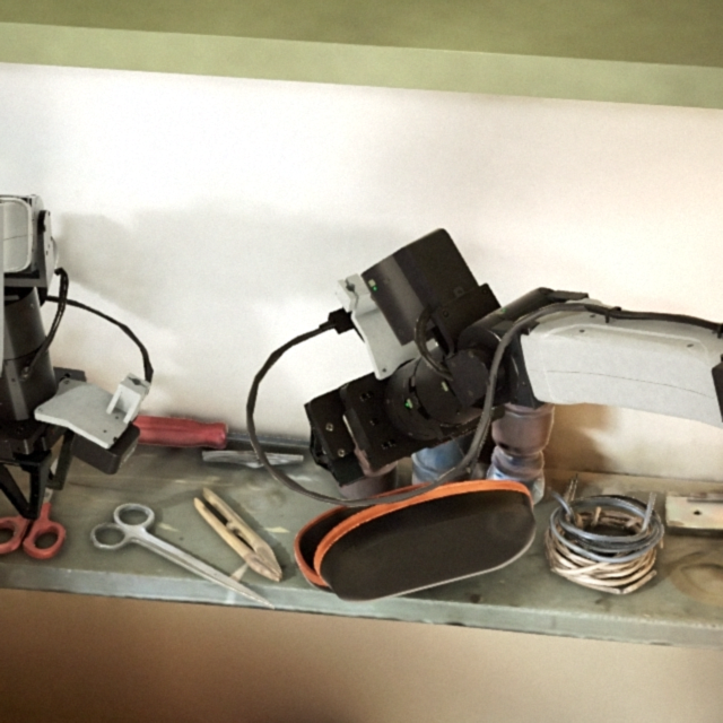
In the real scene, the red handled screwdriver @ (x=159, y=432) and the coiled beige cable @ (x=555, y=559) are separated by 0.4 m, point to point.
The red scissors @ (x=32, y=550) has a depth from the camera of 1.9 m.
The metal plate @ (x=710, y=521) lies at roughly 1.9 m from the camera.
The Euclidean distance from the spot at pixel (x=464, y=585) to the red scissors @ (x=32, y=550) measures 0.4 m.
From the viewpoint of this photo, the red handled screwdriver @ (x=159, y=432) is 2.0 m away.
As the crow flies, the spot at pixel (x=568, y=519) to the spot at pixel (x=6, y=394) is 0.5 m.
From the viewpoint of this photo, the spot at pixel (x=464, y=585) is 1.8 m away.
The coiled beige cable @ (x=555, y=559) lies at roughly 1.8 m from the camera.
